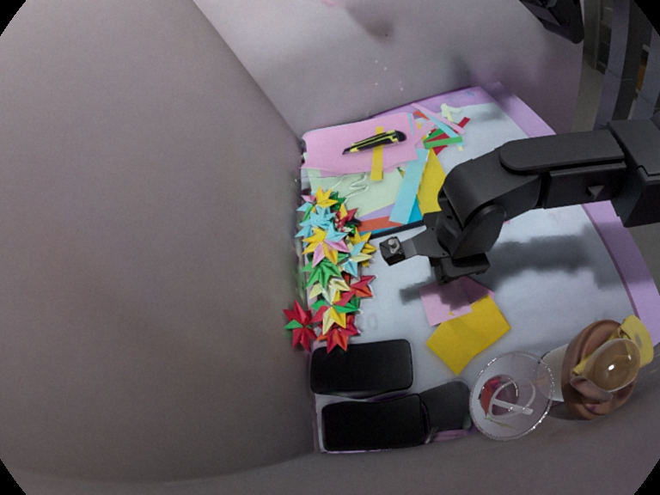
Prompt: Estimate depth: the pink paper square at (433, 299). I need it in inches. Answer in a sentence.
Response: I'd say 16 in.

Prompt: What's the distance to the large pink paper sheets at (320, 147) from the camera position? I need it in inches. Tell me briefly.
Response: Approximately 29 in.

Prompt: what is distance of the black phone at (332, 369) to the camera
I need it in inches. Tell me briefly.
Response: 17 in from the camera.

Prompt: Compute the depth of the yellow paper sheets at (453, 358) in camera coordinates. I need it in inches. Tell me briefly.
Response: 14 in, roughly.

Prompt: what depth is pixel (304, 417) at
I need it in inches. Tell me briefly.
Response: Roughly 15 in from the viewpoint.

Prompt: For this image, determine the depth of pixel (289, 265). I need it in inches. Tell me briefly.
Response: Somewhere near 20 in.

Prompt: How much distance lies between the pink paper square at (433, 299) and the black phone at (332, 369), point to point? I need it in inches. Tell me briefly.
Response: Around 8 in, point to point.

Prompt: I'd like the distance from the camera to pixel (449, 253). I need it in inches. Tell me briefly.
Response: 12 in, roughly.

